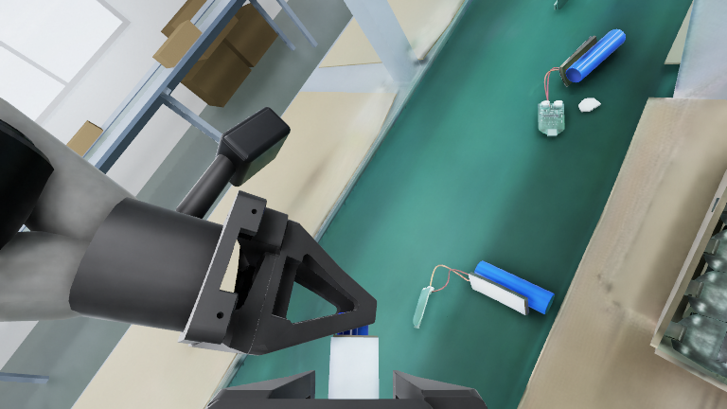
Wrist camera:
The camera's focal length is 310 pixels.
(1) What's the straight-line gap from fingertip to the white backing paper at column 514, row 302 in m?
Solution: About 0.179 metres
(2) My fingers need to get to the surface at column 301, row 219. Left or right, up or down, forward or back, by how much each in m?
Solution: 0.097 metres left / 0.086 metres up / 0.340 metres forward
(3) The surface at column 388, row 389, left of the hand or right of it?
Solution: Right
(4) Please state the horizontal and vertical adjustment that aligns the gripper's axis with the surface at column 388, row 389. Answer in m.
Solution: 0.031 metres right / 0.087 metres down
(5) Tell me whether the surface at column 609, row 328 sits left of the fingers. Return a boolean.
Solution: False
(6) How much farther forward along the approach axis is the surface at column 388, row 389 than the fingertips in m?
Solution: About 0.154 metres
